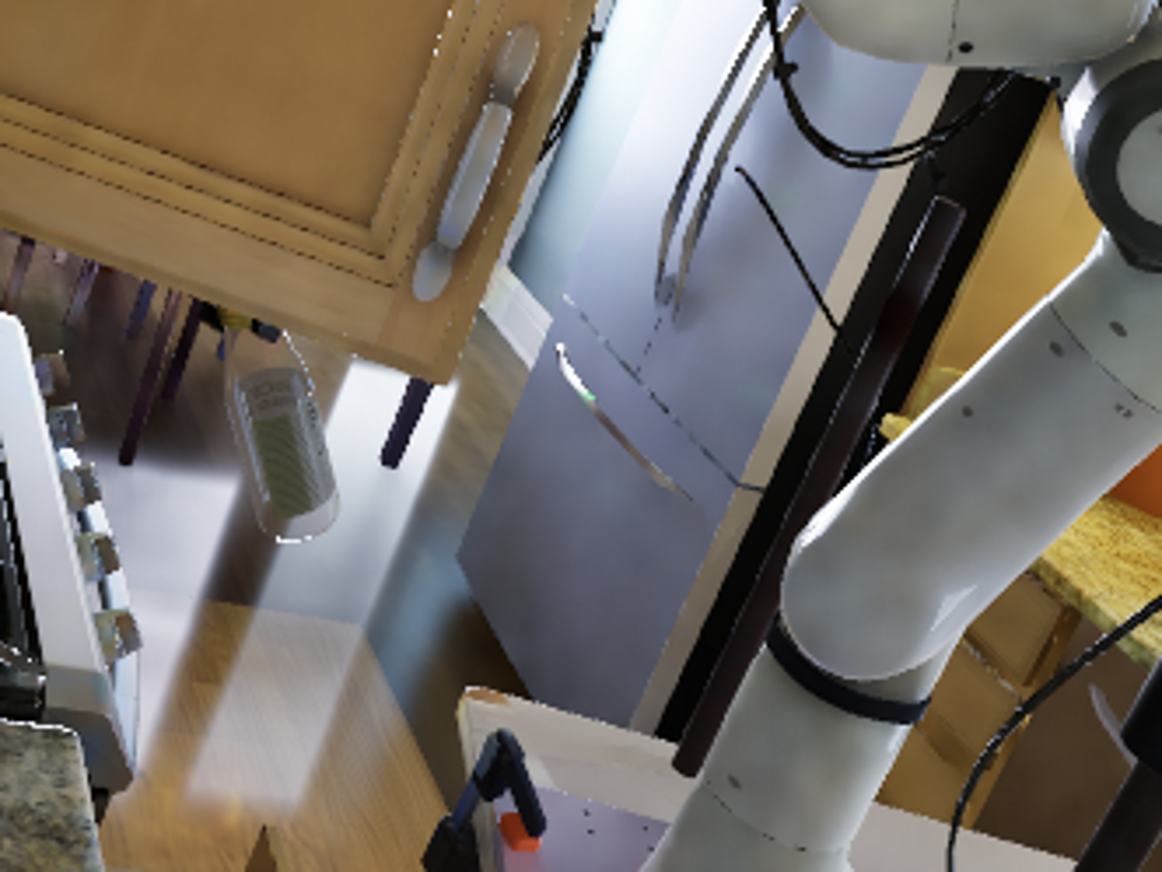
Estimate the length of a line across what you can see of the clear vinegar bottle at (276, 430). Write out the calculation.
Actual span ≈ 5.5 cm
Endpoints: (234, 440), (321, 420)
Span in pixels = √((321 - 234)² + (440 - 420)²) = 89 px
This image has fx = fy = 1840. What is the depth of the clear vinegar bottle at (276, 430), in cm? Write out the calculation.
Depth = focal length × actual span / span in pixels = 1840 × 5.5 / 89 = 113.7 cm
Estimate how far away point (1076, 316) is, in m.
1.092
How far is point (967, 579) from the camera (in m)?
1.103
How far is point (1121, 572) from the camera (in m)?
2.663
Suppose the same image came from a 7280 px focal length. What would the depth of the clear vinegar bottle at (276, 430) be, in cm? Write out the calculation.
Depth = focal length × actual span / span in pixels = 7280 × 5.5 / 89 = 449.9 cm
